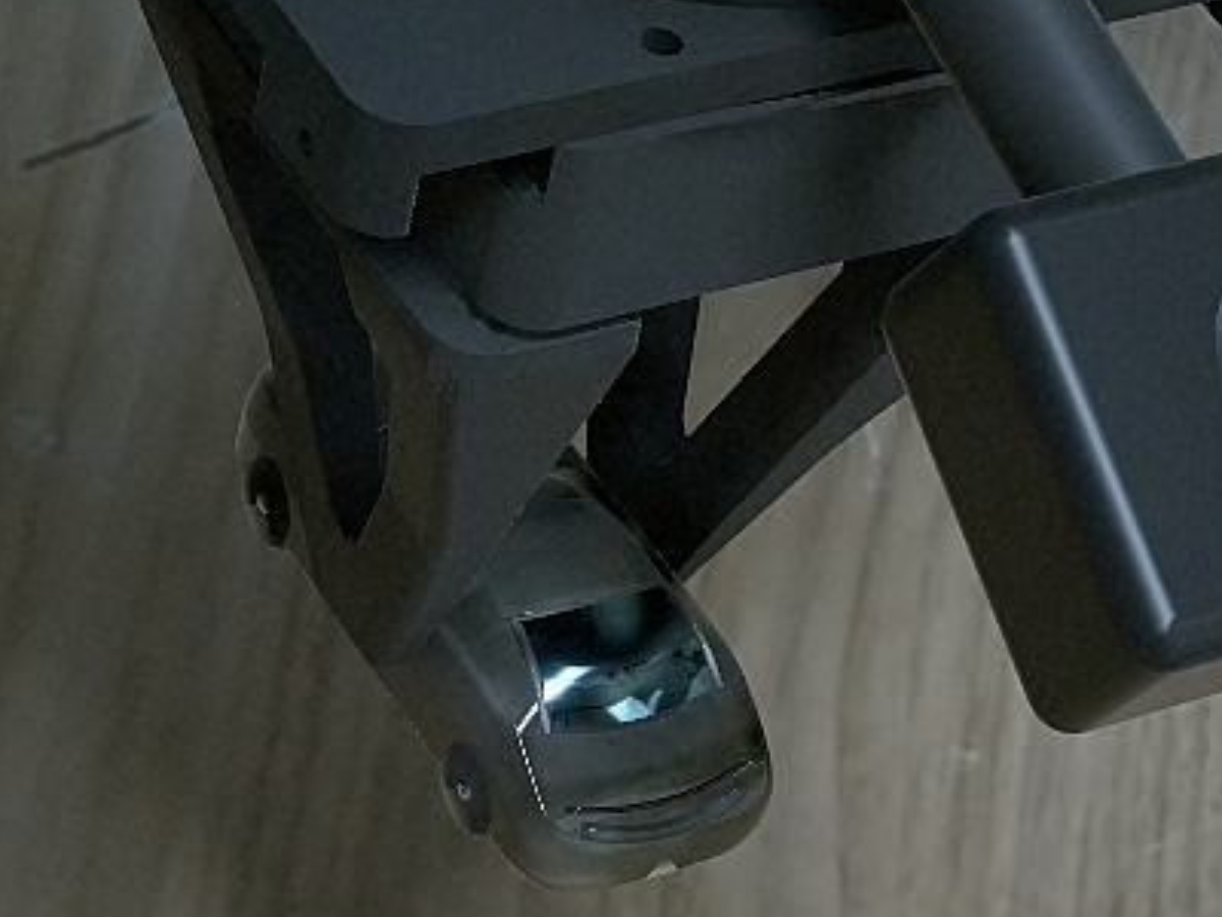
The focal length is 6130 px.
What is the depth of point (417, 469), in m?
0.580
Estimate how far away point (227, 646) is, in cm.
73.8
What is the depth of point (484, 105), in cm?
52.9
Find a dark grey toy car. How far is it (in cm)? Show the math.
Position in the image: (597, 695)
Edges: (446, 800), (702, 608)
Size in the image = sqrt((702 - 446)^2 + (800 - 608)^2) = 320 px
Physical size ≈ 3.3 cm
Distance from the camera = focal length * physical size / size in the image = 6130 * 3.3 / 320 = 63.2 cm
